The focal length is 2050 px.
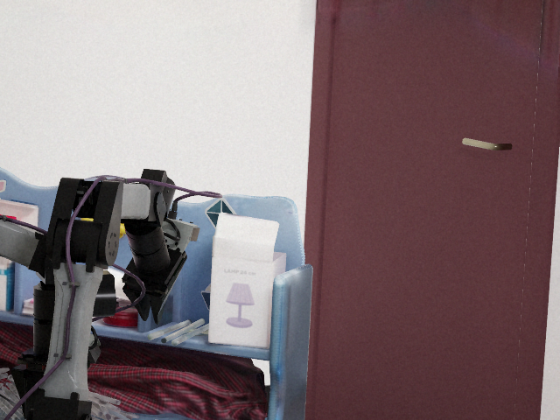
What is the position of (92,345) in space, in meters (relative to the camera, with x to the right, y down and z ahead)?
(-0.297, 0.214, 3.245)

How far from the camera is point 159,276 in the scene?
331.8cm

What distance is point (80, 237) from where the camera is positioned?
9.689 feet

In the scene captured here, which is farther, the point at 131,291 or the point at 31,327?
the point at 31,327

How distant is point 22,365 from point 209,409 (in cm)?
35.4

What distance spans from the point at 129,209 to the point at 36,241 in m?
0.176

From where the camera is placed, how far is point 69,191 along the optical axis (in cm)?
298.8

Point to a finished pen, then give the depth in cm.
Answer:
(157, 332), 341.1 cm

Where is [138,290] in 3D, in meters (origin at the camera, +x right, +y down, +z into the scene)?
(-0.229, 0.130, 3.324)

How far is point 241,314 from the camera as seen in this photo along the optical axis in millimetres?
3373

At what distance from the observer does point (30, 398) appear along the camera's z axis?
127.63 inches

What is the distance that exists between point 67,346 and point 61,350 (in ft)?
0.054

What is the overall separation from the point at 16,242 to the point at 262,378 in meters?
0.518

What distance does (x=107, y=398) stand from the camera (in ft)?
11.145

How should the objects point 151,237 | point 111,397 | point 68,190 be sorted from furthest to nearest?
point 111,397
point 151,237
point 68,190

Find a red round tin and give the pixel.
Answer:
[108, 320]

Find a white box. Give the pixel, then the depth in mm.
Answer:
[236,284], 3369 mm

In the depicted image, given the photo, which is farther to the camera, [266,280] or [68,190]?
[266,280]

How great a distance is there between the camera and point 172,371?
3.441m

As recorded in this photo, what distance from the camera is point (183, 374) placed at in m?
3.435
